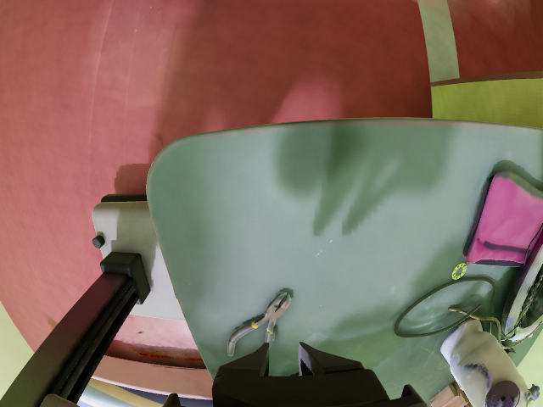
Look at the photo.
Question: So how far away from us is the pink zip pouch located at (503,230) in this picture (cm)? Answer in JSON.
Answer: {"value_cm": 19.3}

Question: So how far away from us is the white mini sewing machine located at (495,368) in this picture (cm)? Answer in JSON.
Answer: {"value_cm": 16.8}

Question: So how far away from us is the cutting pliers located at (271,317) in this picture (cm)? Answer in JSON.
Answer: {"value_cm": 23.3}

